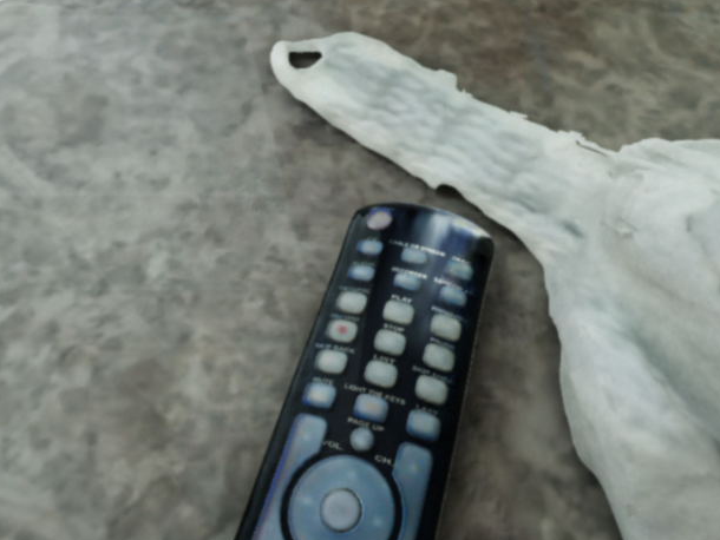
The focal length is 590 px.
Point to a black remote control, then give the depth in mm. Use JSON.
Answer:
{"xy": [383, 377], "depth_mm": 161}

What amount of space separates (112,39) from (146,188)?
9.1 centimetres

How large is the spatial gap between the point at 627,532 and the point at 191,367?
134mm

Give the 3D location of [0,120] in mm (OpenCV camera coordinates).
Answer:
(-150, -62, 244)

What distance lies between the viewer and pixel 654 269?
6.14 inches

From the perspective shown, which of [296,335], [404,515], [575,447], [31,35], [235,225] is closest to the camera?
[404,515]

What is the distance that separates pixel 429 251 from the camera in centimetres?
18.3

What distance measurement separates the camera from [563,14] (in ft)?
0.88

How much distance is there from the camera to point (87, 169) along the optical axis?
230 mm

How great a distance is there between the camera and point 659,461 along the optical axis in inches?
5.69

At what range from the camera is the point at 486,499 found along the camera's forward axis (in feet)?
0.56

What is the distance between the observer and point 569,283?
189mm

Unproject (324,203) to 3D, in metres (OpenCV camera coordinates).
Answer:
(-0.013, -0.025, 0.220)

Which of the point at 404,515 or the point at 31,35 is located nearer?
the point at 404,515

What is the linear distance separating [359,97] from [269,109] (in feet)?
0.13

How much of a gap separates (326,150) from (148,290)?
0.281 feet

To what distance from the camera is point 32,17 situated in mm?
275

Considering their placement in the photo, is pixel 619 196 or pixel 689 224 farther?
pixel 619 196
